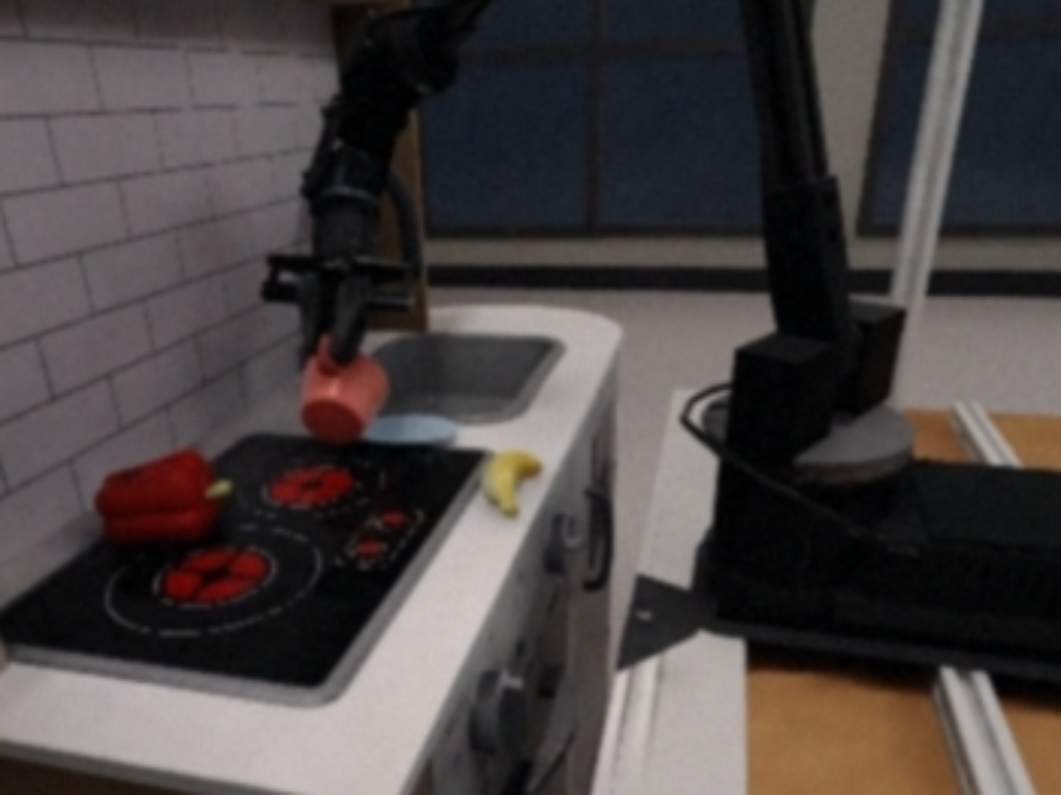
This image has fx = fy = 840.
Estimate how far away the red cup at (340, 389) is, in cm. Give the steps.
Actual span ≈ 6.2 cm
Endpoints: (317, 437), (359, 353)
Span in the image = √((359 - 317)² + (437 - 353)²) = 94 px
Distance = focal length · actual span / span in the image = 840 · 6.2 / 94 = 55.4 cm
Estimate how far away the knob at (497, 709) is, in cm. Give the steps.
Actual span ≈ 4.1 cm
Endpoints: (497, 668), (497, 757)
Span in the image = 757 - 668 = 89 px
Distance = focal length · actual span / span in the image = 840 · 4.1 / 89 = 38.7 cm
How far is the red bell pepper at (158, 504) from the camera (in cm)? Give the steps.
Actual span ≈ 7.1 cm
Endpoints: (103, 522), (229, 482)
Span in the image = √((229 - 103)² + (522 - 482)²) = 132 px
Distance = focal length · actual span / span in the image = 840 · 7.1 / 132 = 45.2 cm
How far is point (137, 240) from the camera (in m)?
0.55
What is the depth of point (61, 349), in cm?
49.5
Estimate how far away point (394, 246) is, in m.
0.86
